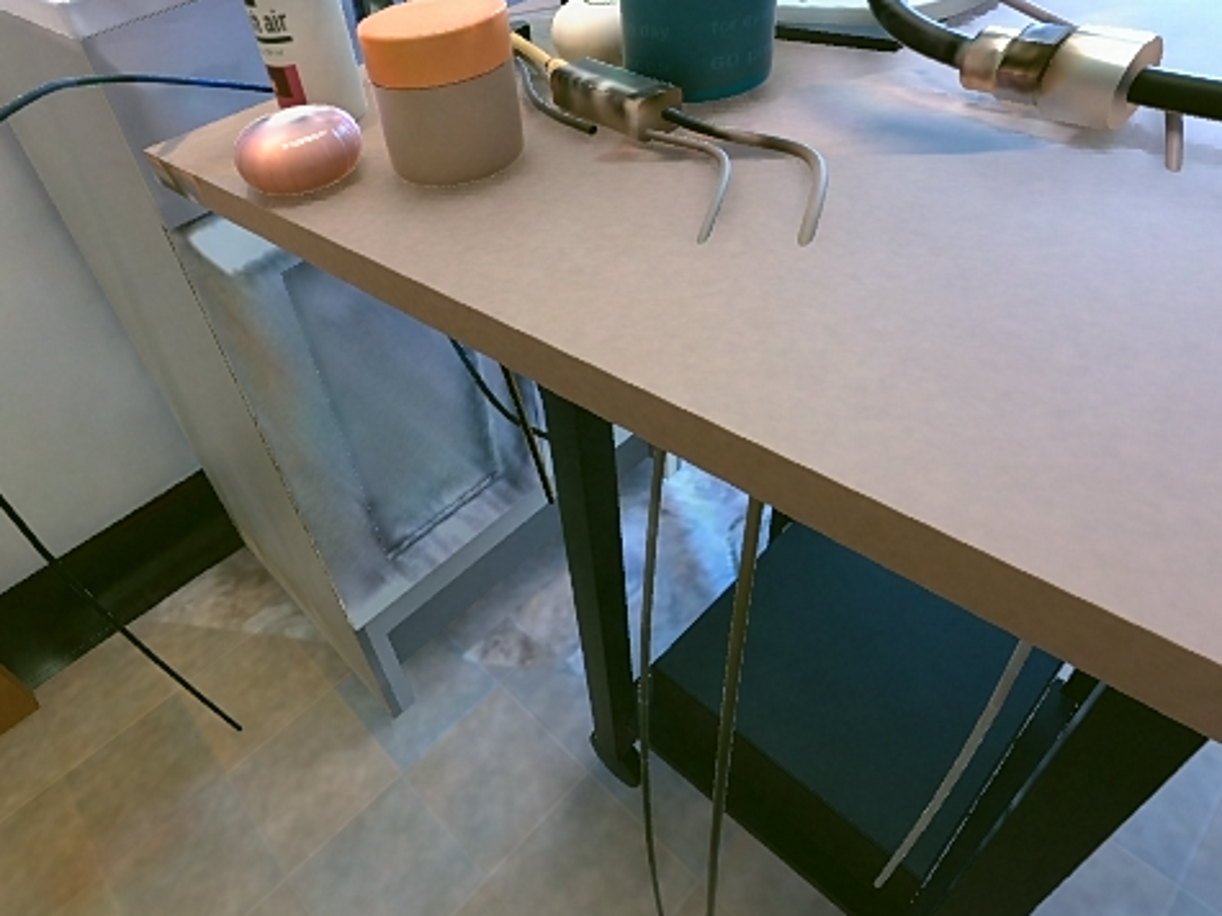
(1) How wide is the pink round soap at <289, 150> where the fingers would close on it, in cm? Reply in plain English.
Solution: Width-wise, the pink round soap at <289, 150> comes in at 5.0 cm.
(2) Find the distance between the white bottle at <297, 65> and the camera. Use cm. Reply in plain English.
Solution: Relative to the camera, the white bottle at <297, 65> sits at a depth of 33.7 cm.
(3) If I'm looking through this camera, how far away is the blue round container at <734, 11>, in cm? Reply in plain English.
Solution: From the viewpoint of this photo, the blue round container at <734, 11> is 29.5 cm away.
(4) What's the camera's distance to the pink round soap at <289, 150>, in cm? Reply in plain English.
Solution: The camera depth at the pink round soap at <289, 150> is 29.4 cm.
